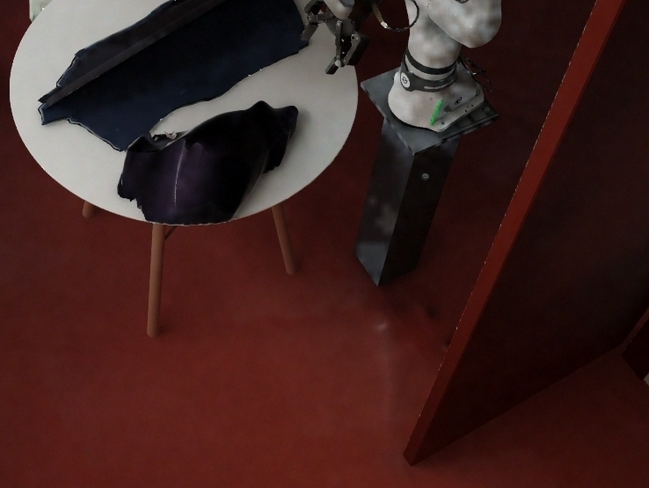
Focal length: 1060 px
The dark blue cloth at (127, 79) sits 8.0 ft from the camera.
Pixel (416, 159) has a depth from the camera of 8.3 ft.
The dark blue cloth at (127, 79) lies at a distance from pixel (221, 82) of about 0.7 ft.
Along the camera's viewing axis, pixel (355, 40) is 6.2 ft out.
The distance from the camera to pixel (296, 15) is 8.5 ft.
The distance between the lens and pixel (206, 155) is 7.1 ft.
